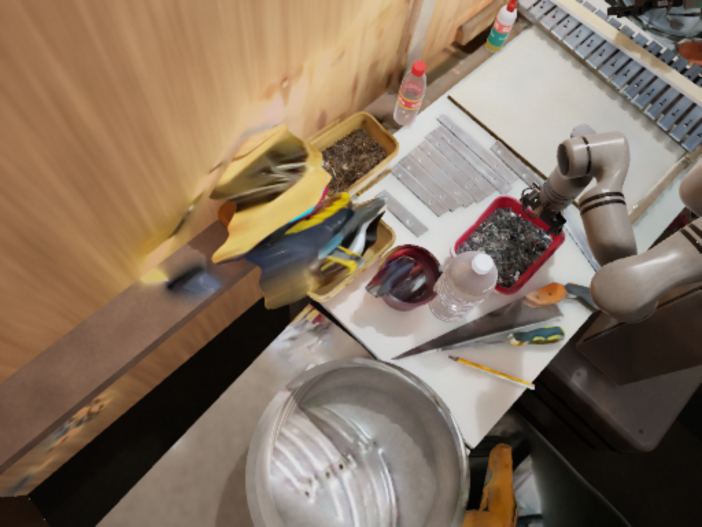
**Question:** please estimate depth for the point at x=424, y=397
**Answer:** 0.92 meters

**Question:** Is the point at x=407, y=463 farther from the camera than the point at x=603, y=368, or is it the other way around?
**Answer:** the point at x=603, y=368

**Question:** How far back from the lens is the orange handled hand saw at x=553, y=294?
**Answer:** 1.10 meters

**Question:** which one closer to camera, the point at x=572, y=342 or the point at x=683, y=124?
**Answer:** the point at x=683, y=124

